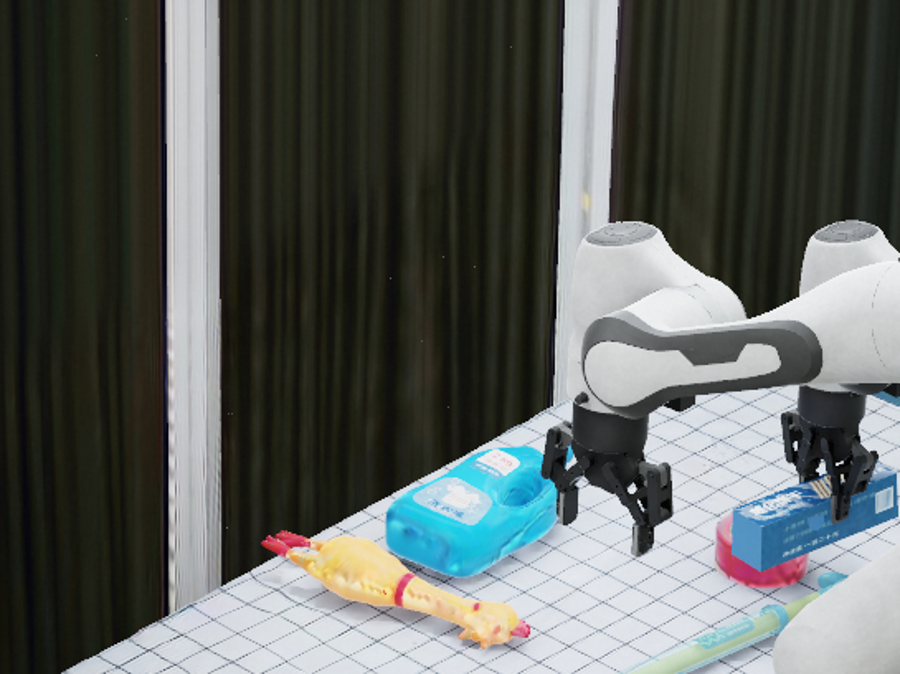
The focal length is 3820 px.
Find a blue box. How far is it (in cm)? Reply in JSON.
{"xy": [803, 524], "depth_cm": 421.3}
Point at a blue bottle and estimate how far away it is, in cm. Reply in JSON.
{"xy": [489, 527], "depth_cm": 431.1}
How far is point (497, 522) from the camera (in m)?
4.322
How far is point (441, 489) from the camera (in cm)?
436.9
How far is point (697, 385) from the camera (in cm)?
349.4
